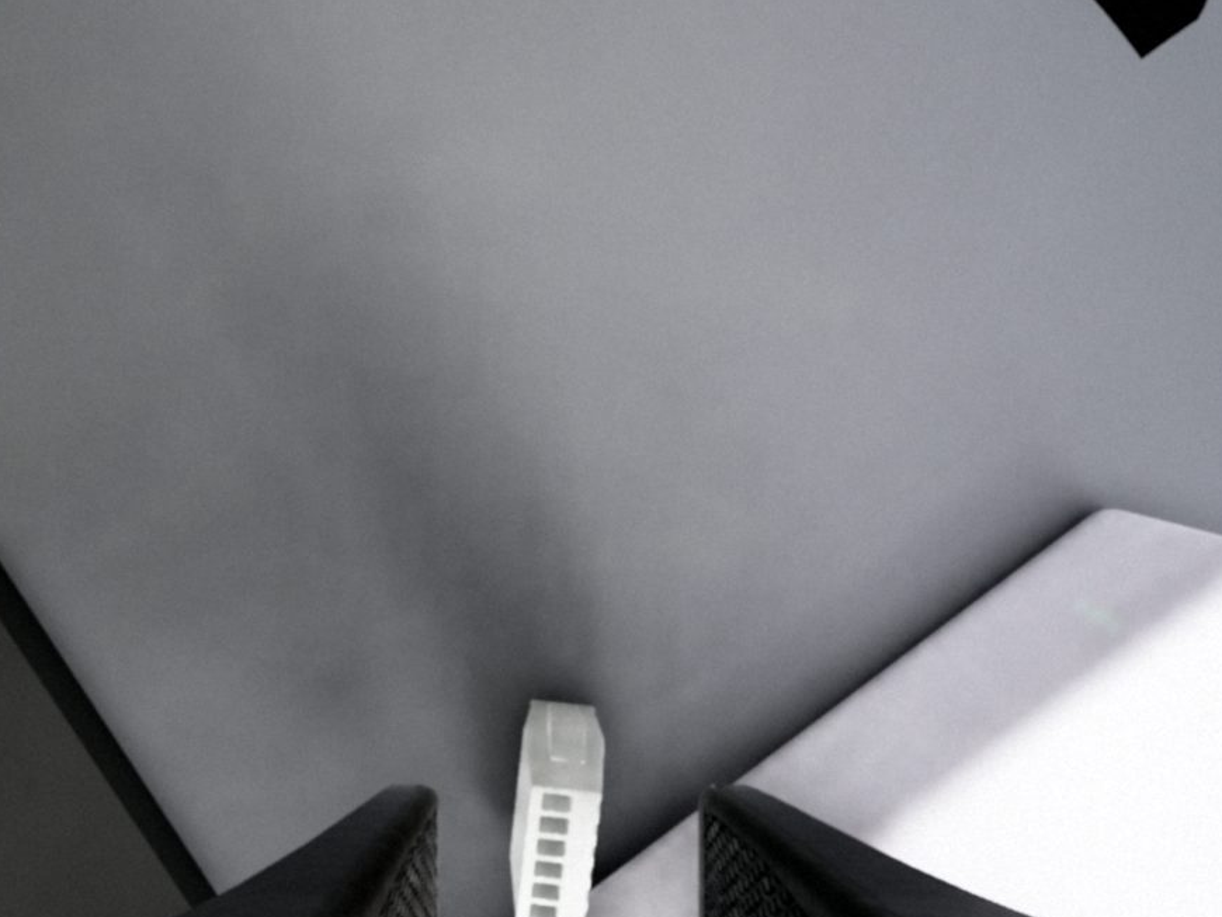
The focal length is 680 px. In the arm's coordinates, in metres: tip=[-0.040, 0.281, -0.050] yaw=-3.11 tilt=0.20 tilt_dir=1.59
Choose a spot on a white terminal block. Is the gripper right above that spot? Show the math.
White terminal block: at (563, 830)
Going straight down, the gripper lands at: (559, 755)
Gap right in the image ≈ 0.000 m
Gap up in the image ≈ -0.006 m
Image right, in the arm's axes = (cos(yaw), sin(yaw)) = (cos(-3.11), sin(-3.11)) = (-1.000, -0.032)
Image up, in the arm's axes = (-sin(yaw), cos(yaw)) = (0.032, -1.000)
Move = gap right × image right + gap up × image up = 0.000 × (-1.000, -0.032) + (-0.006) × (0.032, -1.000) = (0.000, 0.006) m
Target = tip + move = (-0.040, 0.281) + (0.000, 0.006) = (-0.040, 0.287) m
Distance to move = √(0.000² + 0.006²) = 0.006 m
Lined up (within 0.02 m)? 0.006 < 0.02, so yes
